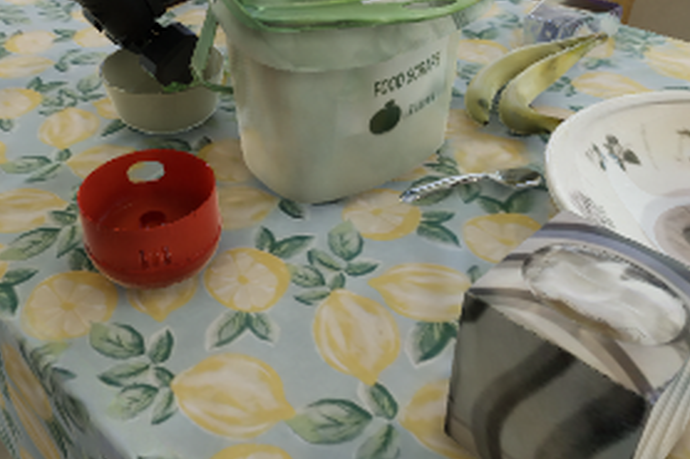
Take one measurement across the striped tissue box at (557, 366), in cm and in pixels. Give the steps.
Actual size: about 15.9 cm
Edges: (459, 321), (684, 425)
Size in pixels = sqrt((684 - 459)^2 + (425 - 321)^2) = 248 px
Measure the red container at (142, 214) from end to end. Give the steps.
Actual size: about 11.4 cm
Edges: (82, 231), (218, 207)
Size in pixels = sqrt((218 - 82)^2 + (231 - 207)^2) = 138 px
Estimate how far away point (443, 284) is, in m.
0.619
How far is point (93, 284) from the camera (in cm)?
63.8
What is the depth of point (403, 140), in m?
0.719
